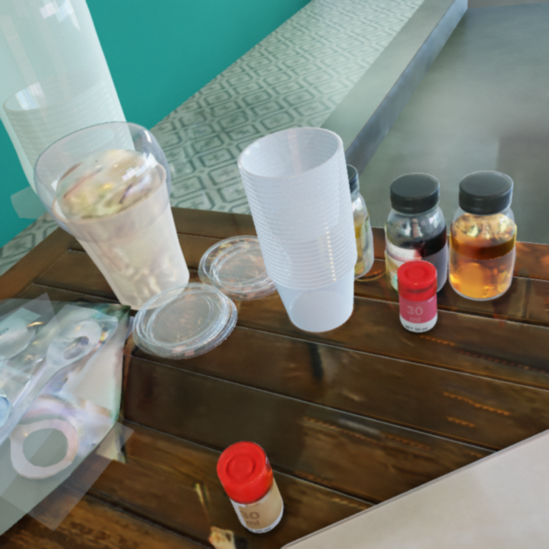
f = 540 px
viewer distance to the red capped pink bottle @ 423,314: 365 mm
the orange syrup bottle @ 492,249 range from camera: 356 mm
3D dist the wrapped spoon @ 78,441 to the orange syrup bottle @ 492,249: 293 mm
the wrapped spoon @ 78,441 vs the clear lid @ 229,264 farther: The clear lid
the surface at 330,544 depth value: 263 mm
depth of the surface at 495,187: 343 mm
